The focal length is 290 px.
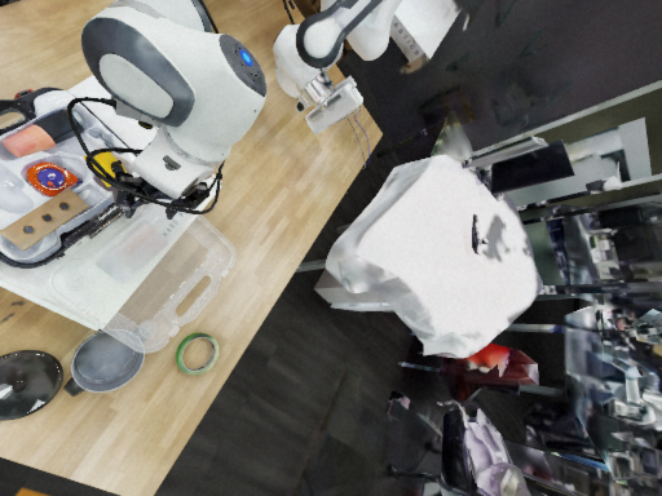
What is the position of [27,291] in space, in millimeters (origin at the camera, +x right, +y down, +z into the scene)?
(-525, 75, 503)

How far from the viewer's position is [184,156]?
38.8 cm

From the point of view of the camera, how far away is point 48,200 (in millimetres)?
493

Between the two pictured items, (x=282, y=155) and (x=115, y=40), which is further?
(x=282, y=155)

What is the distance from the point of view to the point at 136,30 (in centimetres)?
28.4

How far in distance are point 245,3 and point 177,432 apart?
1351 mm

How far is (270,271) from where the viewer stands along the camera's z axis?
93.8 cm

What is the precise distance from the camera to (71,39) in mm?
686

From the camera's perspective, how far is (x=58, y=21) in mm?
676

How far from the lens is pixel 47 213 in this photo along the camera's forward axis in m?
0.492

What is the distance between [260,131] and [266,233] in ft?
1.158

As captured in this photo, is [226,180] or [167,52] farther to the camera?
[226,180]

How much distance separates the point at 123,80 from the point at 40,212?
0.344 meters

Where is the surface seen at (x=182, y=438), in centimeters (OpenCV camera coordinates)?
(-36.4, 46.9, 71.6)

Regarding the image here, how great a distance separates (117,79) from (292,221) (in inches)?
28.71

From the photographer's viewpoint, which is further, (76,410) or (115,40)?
(76,410)

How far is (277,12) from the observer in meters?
1.116
